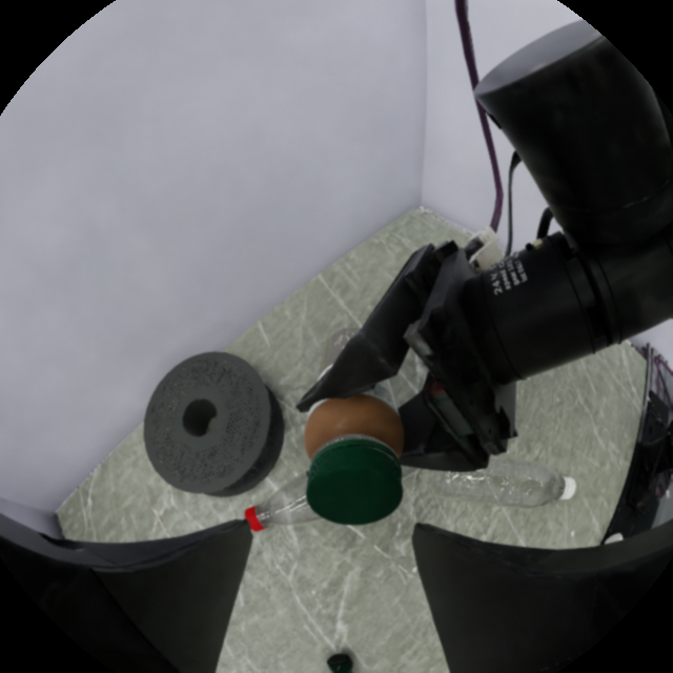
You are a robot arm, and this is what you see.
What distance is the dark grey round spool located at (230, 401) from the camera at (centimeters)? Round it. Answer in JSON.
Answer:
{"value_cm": 33}
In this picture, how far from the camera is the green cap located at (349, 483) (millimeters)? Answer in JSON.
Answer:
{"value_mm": 94}
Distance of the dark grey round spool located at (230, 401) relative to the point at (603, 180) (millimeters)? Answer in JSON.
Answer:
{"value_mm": 374}
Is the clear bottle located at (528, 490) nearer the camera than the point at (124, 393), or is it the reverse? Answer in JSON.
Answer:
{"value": "clear bottle located at (528, 490)"}
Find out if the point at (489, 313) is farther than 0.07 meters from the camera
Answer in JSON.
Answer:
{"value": true}
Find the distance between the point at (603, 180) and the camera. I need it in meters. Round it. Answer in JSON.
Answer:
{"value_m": 0.04}
